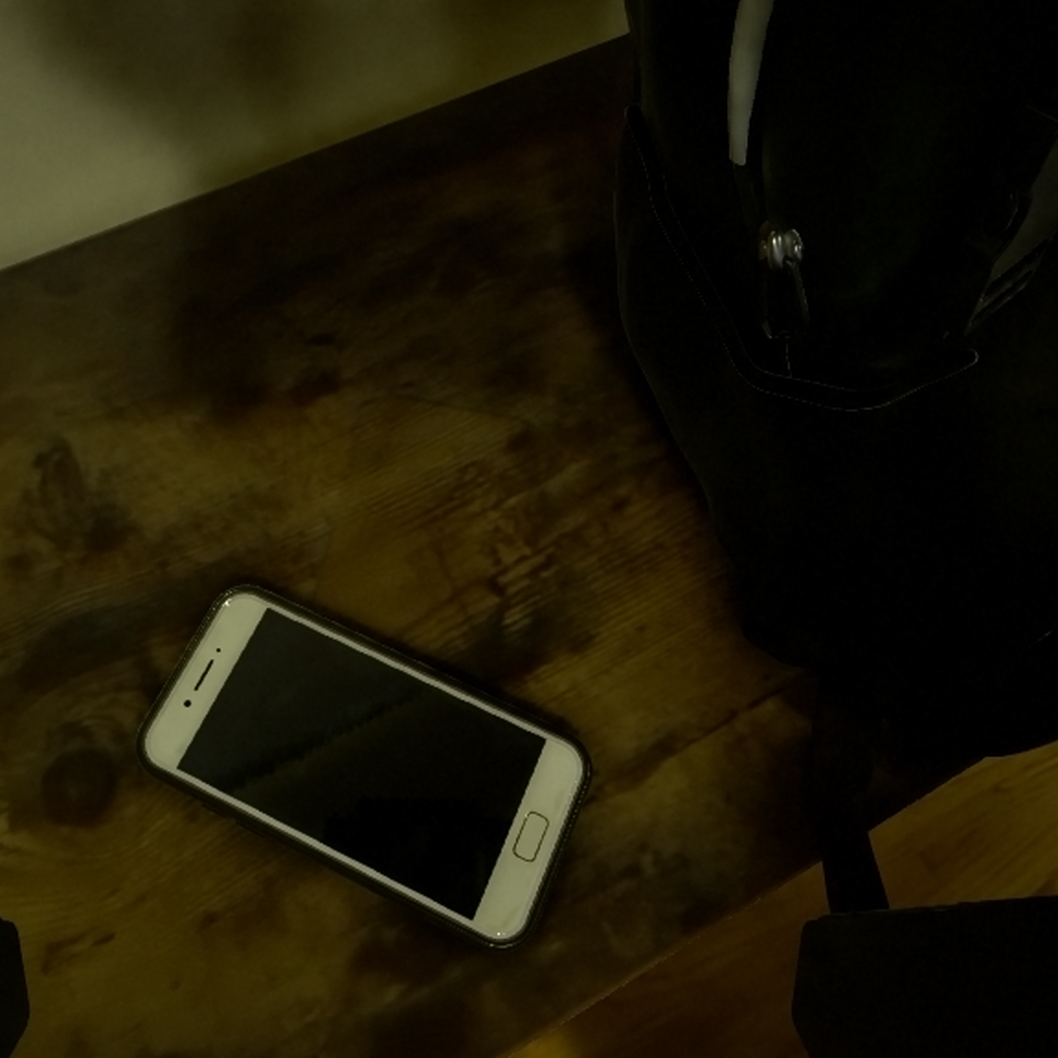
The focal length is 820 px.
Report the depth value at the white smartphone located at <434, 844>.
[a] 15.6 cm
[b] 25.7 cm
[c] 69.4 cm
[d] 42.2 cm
b
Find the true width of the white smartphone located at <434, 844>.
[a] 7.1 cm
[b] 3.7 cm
a
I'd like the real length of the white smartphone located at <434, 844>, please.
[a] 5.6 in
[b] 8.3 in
a
